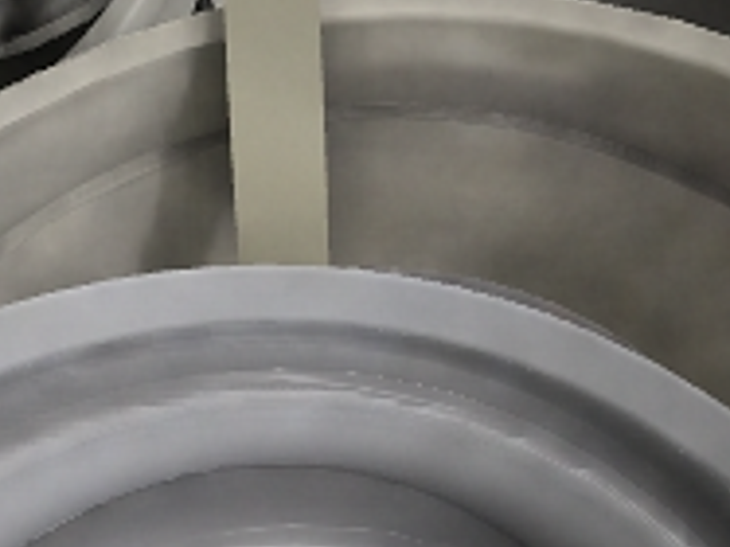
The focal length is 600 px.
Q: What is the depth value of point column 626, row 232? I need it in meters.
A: roughly 0.09 m
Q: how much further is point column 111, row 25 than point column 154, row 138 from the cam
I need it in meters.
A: roughly 0.03 m
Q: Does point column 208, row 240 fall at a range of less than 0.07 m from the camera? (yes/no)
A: no
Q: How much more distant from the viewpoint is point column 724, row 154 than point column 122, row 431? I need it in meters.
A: roughly 0.05 m
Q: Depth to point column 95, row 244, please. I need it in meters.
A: roughly 0.09 m
